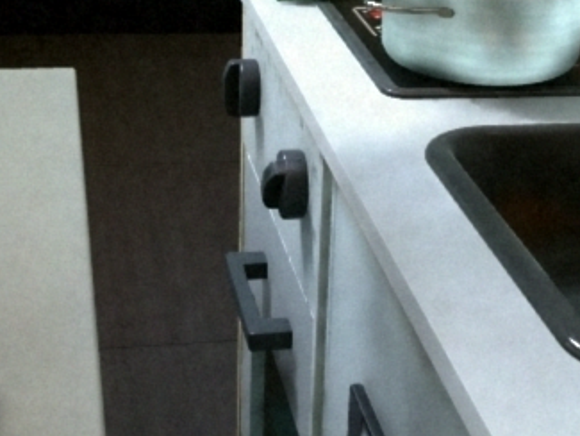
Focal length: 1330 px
### Depth-wise, which is further back, pixel x=309, y=52 or pixel x=441, y=267?
Pixel x=309, y=52.

### What's the distance from my viewpoint to the pot at x=445, y=25? (in millimeters)
684 mm.

### Now find how far the oven knob at x=291, y=183 is from the pot at x=445, y=25. (in millimeters)
121 mm.

### Depth-wise, which is further back, the oven knob at x=291, y=183 or pixel x=65, y=56?
Pixel x=65, y=56.

### How far from the camera would you say pixel x=388, y=320 is? (in millimeters)
557 mm.

### From where this photo was taken, how far away is pixel x=152, y=397? (in millimeters)
1479 mm.

